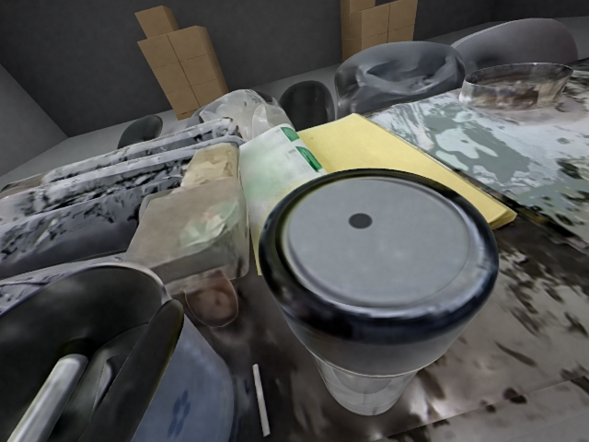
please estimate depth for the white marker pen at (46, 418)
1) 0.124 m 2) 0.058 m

1

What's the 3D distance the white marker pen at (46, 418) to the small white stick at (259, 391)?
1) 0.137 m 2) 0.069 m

1

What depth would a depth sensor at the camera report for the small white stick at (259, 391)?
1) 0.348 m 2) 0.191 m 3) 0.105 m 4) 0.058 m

2

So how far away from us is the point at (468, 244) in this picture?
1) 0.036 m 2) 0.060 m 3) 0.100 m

2

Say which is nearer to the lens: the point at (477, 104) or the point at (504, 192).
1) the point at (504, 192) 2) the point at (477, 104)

1

